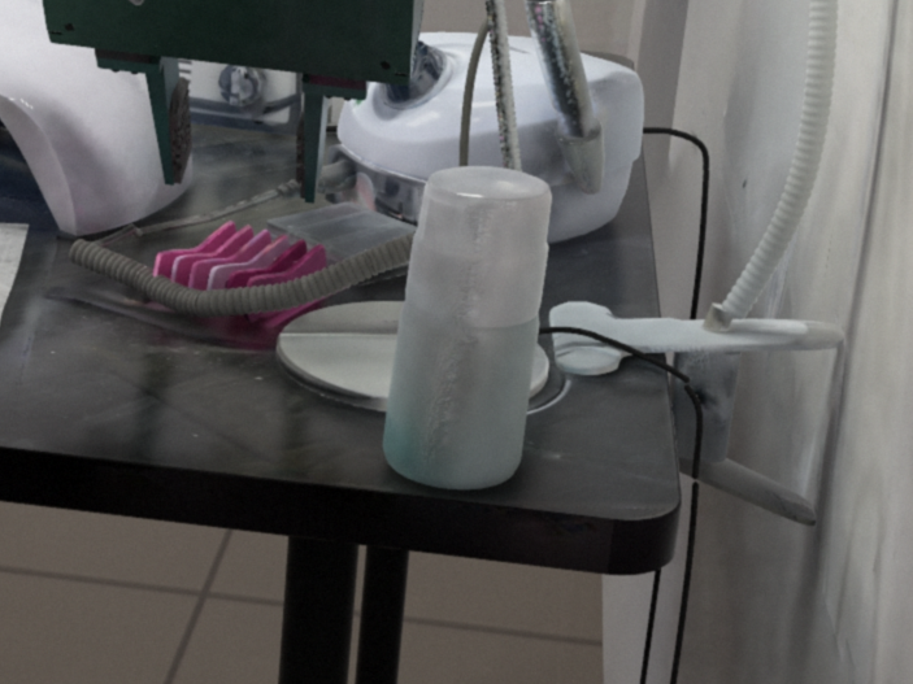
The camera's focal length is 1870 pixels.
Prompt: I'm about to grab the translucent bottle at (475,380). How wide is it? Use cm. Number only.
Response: 4.6

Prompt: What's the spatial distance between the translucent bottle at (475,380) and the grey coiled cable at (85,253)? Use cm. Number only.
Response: 23.1

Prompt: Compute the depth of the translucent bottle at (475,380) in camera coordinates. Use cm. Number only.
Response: 59.6

